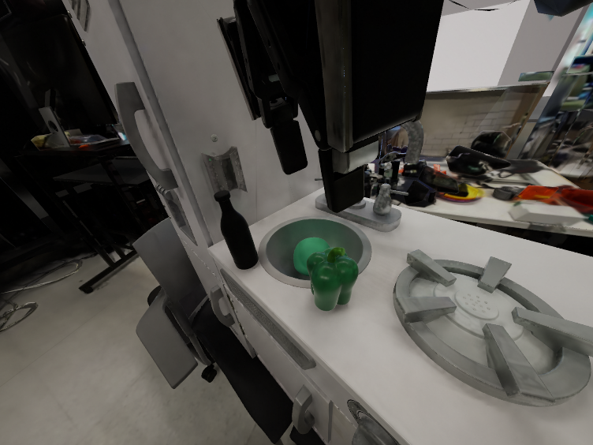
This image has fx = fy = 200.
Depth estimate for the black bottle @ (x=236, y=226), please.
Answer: 22.4 cm
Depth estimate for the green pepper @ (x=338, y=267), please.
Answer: 17.8 cm
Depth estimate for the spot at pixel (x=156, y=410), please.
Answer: 83.3 cm
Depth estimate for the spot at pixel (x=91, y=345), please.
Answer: 108.5 cm
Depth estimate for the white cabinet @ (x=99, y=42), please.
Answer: 24.1 cm
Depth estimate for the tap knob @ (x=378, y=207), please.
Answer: 31.2 cm
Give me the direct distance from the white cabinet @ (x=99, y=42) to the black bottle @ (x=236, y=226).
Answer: 29.1 cm
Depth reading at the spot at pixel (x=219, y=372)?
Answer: 93.1 cm
